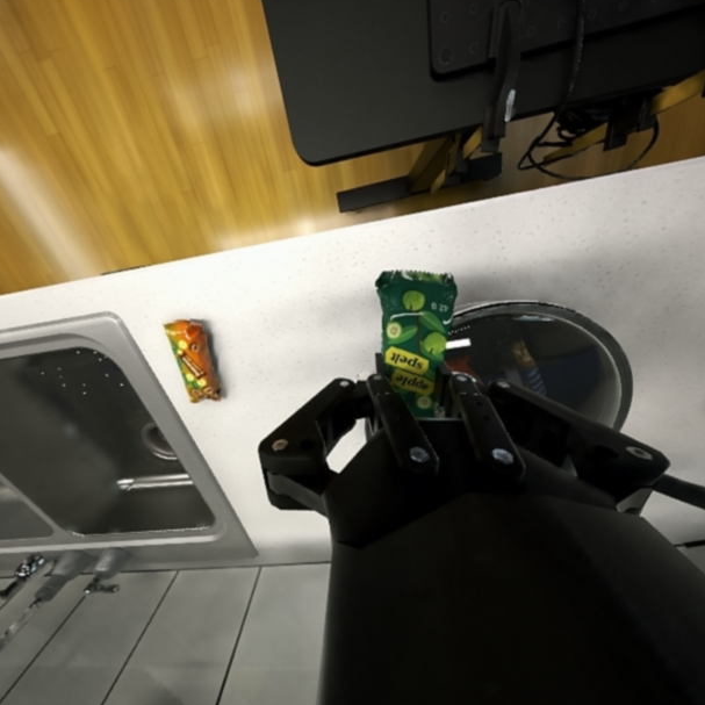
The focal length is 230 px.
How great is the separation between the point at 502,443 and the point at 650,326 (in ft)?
1.20

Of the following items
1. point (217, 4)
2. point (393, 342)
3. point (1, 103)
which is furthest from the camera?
point (1, 103)

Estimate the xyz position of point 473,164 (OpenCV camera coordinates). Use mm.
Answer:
(444, -700, 818)

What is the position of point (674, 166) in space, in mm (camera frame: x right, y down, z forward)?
(297, -173, 205)

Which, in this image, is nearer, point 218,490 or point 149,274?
point 149,274

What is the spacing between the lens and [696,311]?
0.26 metres

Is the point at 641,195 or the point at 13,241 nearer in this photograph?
the point at 641,195

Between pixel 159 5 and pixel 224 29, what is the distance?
0.718ft

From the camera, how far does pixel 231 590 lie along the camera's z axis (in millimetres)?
493

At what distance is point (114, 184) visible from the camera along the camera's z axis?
37.45 inches

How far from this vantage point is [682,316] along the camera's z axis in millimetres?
262

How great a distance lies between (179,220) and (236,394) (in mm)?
1120

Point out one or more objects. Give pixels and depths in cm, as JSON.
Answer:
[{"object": "orange snack bar", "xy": [196, 351], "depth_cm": 27.7}, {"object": "faucet spout", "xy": [2, 640], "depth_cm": 41.8}]

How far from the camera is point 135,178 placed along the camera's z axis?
939 mm

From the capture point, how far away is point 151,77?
80.4cm

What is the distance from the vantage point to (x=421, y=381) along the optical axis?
14.9 centimetres

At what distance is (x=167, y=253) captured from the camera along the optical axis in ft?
3.49

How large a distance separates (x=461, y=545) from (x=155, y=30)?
5.021 ft
